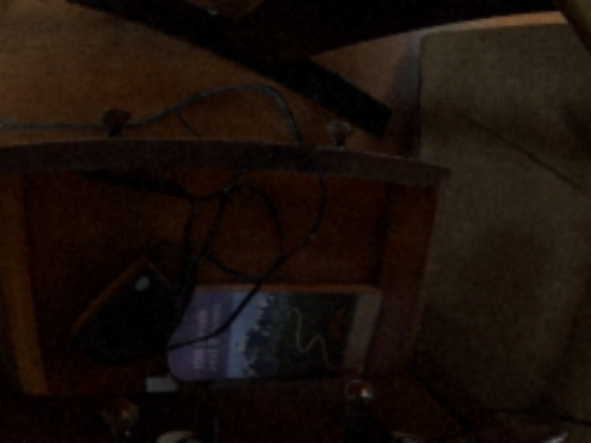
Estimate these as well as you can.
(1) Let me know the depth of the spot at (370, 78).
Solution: That's 88.8 cm.
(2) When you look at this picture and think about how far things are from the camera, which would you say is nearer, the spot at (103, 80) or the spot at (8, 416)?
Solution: The nearer one is the spot at (8, 416).
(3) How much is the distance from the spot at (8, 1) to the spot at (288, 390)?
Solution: Best guess: 81.0 cm.
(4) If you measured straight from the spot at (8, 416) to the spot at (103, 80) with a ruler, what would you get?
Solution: Approximately 63.3 cm.
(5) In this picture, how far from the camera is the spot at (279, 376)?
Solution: I'd say 42.9 cm.
